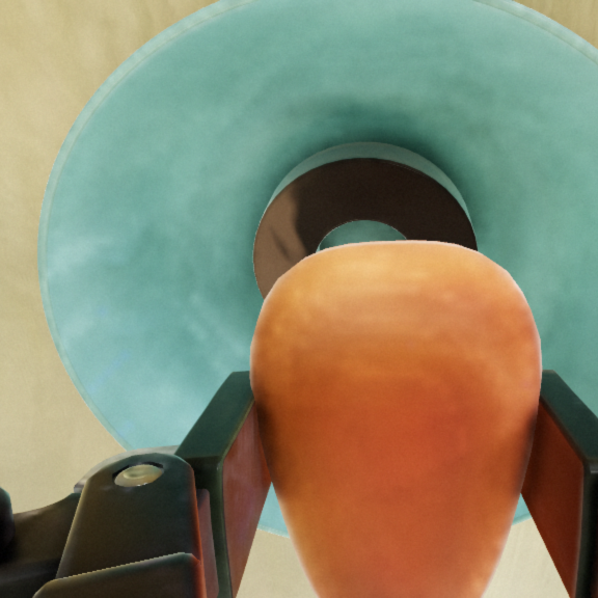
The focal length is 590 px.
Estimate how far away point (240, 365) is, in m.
0.223
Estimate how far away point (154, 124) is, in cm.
16.1
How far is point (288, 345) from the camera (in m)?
0.087
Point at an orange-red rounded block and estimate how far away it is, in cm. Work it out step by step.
Position in the image: (420, 477)
Edge pixels: (257, 418), (536, 418)
Apparent span = 536 - 257 = 279 px
Actual span ≈ 4.4 cm
Depth = focal length × actual span / apparent span = 590 × 4.4 / 279 = 9.3 cm
